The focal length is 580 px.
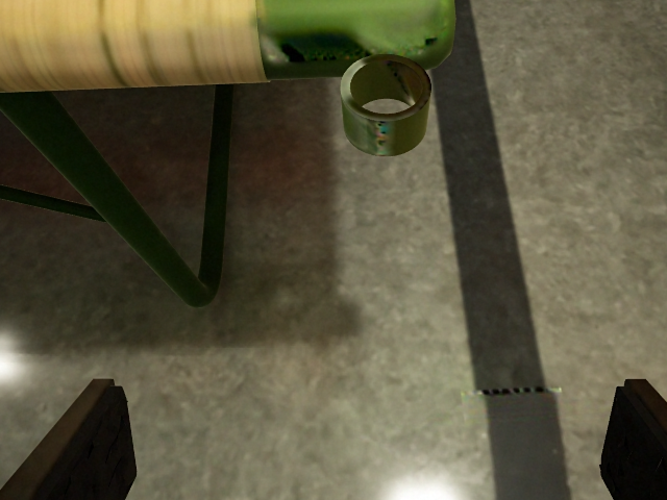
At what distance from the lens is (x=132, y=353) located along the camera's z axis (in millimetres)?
674

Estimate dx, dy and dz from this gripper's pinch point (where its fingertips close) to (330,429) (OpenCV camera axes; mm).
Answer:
(-10, 156, 506)

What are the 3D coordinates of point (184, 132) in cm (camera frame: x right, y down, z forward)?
(-20.6, -16.3, 81.6)

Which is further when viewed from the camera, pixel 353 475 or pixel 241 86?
pixel 241 86

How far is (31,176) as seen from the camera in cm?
79.6

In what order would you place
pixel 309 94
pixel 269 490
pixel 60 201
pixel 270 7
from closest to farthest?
pixel 270 7 < pixel 60 201 < pixel 269 490 < pixel 309 94

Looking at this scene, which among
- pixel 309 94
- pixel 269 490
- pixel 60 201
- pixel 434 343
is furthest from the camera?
pixel 309 94

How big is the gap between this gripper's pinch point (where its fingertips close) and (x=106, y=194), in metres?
0.330

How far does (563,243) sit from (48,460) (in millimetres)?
697

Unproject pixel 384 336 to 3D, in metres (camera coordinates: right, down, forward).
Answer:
(0.058, 0.100, 0.666)

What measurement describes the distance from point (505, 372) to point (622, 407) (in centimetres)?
55.9

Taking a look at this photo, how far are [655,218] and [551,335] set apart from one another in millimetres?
216

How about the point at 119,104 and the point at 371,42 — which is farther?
the point at 119,104

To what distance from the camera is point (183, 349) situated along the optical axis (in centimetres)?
67.3

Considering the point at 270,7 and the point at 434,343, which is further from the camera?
the point at 434,343

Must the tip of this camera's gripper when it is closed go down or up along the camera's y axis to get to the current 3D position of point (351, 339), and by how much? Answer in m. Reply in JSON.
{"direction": "down", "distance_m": 0.066}

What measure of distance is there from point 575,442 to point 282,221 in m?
0.423

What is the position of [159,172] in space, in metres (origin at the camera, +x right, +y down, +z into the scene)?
(-0.232, -0.104, 0.788)

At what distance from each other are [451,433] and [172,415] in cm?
30.2

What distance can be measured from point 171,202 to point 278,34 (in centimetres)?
55.1

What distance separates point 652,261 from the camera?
2.260 feet

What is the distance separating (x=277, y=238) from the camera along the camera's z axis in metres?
0.732

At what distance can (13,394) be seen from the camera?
661 mm

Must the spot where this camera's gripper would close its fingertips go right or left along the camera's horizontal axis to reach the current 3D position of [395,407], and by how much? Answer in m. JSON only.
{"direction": "right", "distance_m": 0.060}

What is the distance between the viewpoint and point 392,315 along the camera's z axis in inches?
26.66

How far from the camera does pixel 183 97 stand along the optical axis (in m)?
0.846

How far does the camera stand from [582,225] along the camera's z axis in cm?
71.7
